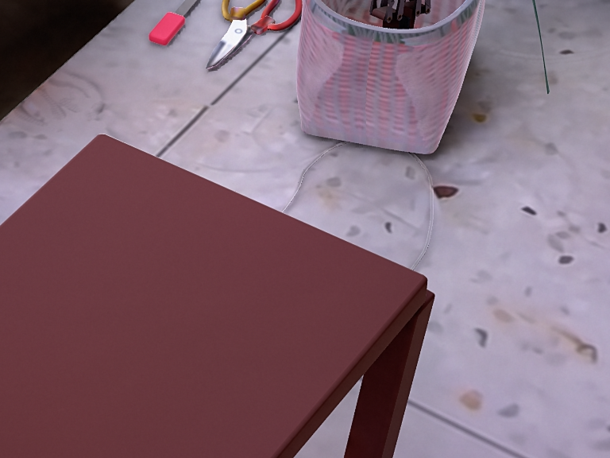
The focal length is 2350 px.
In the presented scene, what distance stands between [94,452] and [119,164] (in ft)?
1.182

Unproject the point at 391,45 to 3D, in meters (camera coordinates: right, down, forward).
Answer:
(0.103, -0.218, 2.798)

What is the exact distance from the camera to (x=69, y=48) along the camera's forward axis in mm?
3170

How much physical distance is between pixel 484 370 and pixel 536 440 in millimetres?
115

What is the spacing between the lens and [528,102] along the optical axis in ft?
9.860

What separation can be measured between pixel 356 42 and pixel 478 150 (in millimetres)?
235

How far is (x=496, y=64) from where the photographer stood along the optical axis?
3.061 m

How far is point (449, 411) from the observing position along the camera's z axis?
8.535ft

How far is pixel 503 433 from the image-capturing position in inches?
101.58

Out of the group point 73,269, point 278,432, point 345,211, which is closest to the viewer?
point 278,432

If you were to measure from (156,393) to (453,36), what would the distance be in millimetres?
965

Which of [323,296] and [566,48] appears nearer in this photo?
[323,296]

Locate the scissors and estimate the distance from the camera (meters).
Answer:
(238, 32), 3.077 meters

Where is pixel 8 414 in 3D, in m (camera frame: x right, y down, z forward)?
(-0.247, 0.155, 1.961)

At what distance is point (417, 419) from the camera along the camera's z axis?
2.591m

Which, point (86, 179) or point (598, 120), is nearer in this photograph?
point (86, 179)

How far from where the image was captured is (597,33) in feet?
10.226

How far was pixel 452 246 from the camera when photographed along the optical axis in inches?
110.20
